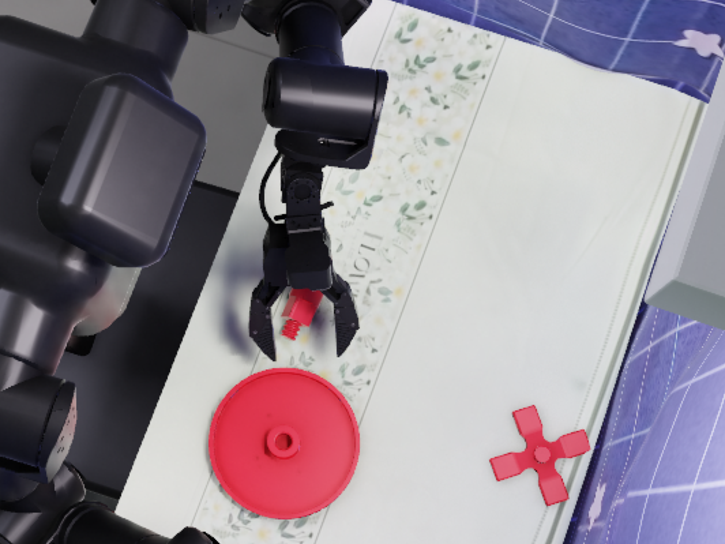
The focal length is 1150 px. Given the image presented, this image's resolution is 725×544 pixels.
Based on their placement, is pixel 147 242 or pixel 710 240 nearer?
pixel 710 240

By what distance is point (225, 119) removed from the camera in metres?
2.401

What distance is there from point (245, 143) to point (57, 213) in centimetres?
146.5

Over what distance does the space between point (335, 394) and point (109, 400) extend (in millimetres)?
589

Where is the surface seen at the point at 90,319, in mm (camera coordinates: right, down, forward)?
(-272, 47, 1134)

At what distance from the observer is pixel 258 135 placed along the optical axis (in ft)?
7.855

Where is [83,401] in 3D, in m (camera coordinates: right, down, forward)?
(-0.478, 0.222, 1.933)

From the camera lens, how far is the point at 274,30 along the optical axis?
145.9 centimetres

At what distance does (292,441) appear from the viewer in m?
1.472

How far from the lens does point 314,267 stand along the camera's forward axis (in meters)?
1.245

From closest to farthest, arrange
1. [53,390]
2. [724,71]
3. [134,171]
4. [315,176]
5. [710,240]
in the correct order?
[710,240]
[724,71]
[134,171]
[53,390]
[315,176]

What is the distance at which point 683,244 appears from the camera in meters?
0.457

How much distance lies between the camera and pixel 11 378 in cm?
103.2

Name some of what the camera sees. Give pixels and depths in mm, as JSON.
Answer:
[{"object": "red round base plate", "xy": [275, 462], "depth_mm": 1492}]

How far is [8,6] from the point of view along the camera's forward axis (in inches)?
96.46

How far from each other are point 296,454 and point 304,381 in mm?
98

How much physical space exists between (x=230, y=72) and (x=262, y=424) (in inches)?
44.05

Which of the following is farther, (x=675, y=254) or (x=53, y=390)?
(x=53, y=390)
